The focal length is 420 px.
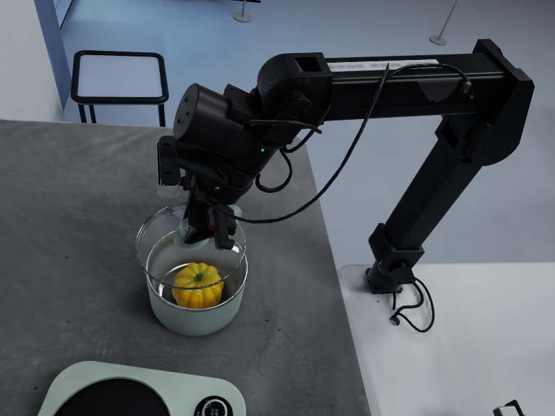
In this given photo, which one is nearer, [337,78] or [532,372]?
[337,78]

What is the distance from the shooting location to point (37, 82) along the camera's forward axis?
1.38 m

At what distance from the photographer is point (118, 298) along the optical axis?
2.256ft

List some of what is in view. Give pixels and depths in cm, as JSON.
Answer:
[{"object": "stool", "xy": [125, 74], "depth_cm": 163.0}]

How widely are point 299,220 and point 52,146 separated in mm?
555

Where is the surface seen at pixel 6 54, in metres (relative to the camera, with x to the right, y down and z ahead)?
(-0.748, -0.423, 1.145)

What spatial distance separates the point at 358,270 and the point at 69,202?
22.62 inches

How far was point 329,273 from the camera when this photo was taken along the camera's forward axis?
793 mm

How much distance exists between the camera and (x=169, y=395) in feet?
1.80

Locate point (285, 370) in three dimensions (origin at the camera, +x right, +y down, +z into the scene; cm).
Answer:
(1.3, 25.7, 65.5)

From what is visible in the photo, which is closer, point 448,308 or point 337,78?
point 337,78

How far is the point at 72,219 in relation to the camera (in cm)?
77.7

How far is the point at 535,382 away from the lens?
70.2cm

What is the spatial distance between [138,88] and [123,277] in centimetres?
107.2

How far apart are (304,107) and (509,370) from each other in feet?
1.98

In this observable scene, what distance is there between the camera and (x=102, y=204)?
812 mm

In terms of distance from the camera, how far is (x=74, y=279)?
2.287ft

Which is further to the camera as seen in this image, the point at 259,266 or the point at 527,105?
the point at 259,266
